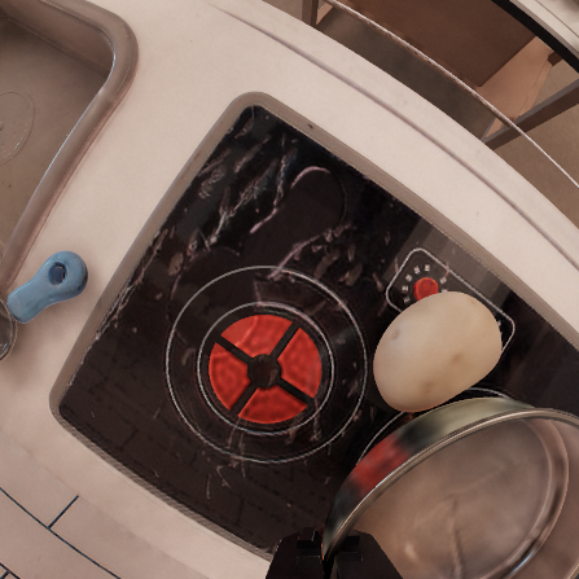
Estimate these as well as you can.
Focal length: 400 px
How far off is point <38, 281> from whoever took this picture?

16.0 cm

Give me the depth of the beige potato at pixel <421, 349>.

14.0 cm

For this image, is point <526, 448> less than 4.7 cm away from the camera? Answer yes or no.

no

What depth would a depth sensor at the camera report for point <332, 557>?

8.6 cm

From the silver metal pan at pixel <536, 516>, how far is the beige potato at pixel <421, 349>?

8.4 cm

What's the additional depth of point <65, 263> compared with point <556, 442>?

4.8 cm

